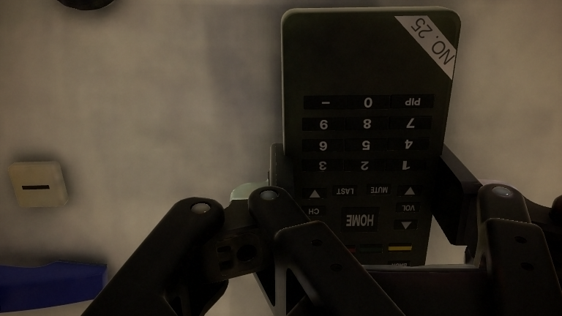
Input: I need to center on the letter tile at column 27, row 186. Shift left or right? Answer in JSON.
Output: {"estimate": "left"}
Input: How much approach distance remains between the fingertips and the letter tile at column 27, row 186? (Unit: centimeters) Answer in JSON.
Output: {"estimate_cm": 0.8}
